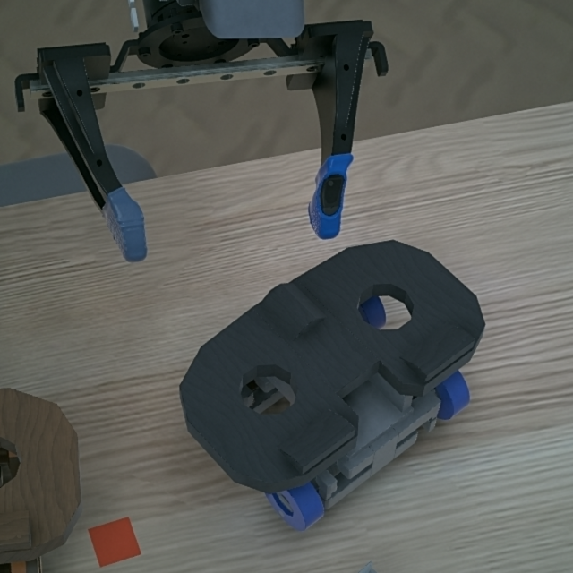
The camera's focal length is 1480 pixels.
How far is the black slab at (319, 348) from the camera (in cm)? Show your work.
Actual size ≈ 9.7 cm
Endpoints: (271, 289), (403, 451)
Size in pixels = √((403 − 271)² + (451 − 289)²) = 209 px
Distance from the camera = focal length × actual size / size in pixels = 1480 × 9.7 / 209 = 68.7 cm
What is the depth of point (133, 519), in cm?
68.1
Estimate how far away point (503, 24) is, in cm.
193.2
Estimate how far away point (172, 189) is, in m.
0.793
